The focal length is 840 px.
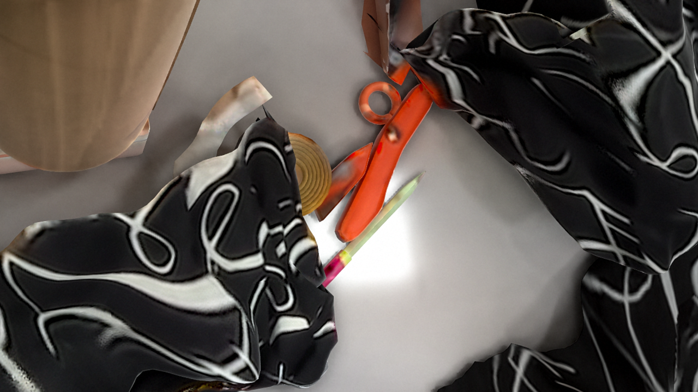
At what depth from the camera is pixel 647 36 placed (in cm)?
35.5

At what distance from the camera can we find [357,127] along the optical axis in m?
0.439

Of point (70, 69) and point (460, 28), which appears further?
point (460, 28)

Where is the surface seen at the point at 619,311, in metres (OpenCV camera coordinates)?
(0.145, 0.062, 0.449)

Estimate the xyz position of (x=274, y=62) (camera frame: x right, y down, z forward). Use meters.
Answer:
(-0.039, -0.069, 0.430)

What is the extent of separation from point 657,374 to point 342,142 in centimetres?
20.4

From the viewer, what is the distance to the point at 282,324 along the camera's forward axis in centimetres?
37.9

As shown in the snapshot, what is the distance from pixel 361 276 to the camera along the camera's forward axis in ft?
1.409

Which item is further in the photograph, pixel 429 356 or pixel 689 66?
pixel 429 356

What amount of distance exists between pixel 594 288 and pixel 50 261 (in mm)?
280

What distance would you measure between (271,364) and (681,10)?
0.782 feet

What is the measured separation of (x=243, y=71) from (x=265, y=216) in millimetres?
94

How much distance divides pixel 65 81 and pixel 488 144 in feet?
0.951

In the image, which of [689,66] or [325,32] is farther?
[325,32]

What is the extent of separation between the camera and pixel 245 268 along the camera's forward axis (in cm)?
36.5

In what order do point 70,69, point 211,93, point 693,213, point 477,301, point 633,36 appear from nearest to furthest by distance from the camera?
point 70,69
point 633,36
point 693,213
point 211,93
point 477,301

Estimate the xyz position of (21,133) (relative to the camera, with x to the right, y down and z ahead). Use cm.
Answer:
(-10.9, -2.1, 27.9)

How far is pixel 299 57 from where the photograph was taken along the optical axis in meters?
0.435

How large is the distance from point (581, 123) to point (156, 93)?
209 mm

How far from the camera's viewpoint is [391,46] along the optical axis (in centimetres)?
43.4

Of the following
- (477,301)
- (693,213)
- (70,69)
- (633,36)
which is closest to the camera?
(70,69)

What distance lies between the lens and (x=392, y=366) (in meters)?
0.428

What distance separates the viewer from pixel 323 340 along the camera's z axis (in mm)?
394
